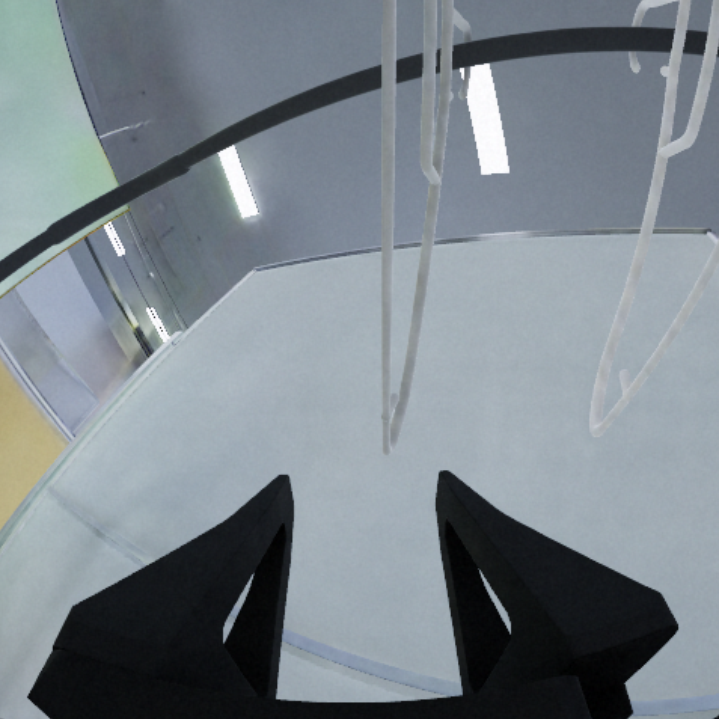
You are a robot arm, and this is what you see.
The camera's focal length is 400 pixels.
depth reading for the black clothes rack at (x=234, y=133) - 30.2 cm
shallower of the white plastic hanger at (x=448, y=20) and pixel (x=490, y=627) - pixel (x=490, y=627)
point-to-point distance the white plastic hanger at (x=448, y=20)–the black clothes rack at (x=234, y=133) - 22.2 cm
depth to pixel (x=493, y=59) - 20.6 cm
pixel (x=490, y=627) / pixel (x=626, y=389) distance - 11.8 cm
viewer distance to pixel (x=493, y=42) - 19.7 cm
depth to pixel (x=48, y=125) - 91.2 cm
